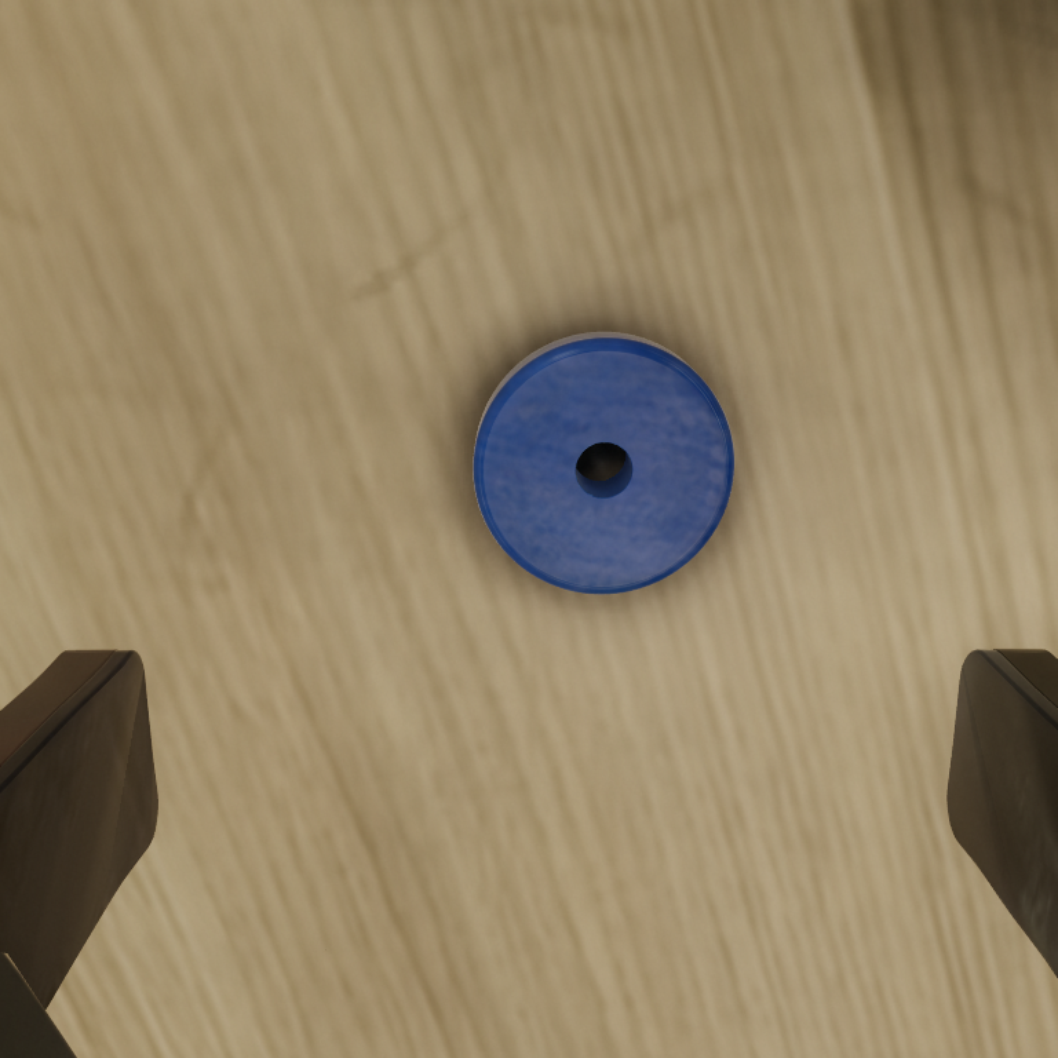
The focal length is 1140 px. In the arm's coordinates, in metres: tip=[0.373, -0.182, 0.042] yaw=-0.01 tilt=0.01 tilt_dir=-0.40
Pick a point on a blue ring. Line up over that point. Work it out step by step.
Blue ring: pixel (686, 459)
Going straight down, the gripper lands at: (544, 576)
Gap right in the picture ≈ 0.020 m
Gap up in the picture ≈ 0.018 m
Picture right, in the arm's axes = (cos(yaw), sin(yaw)) = (cos(-0.01), sin(-0.01)) = (1.000, -0.010)
Picture up, in the arm's axes = (-sin(yaw), cos(yaw)) = (0.010, 1.000)
Move = gap right × picture right + gap up × picture up = 0.020 × (1.000, -0.010) + 0.018 × (0.010, 1.000) = (0.020, 0.018) m
New position = tip + move = (0.373, -0.182) + (0.020, 0.018) = (0.393, -0.164) m
Distance to move = √(0.020² + 0.018²) = 0.027 m
Lined up before moving (within 0.02 m)? 0.027 ≥ 0.02, so no
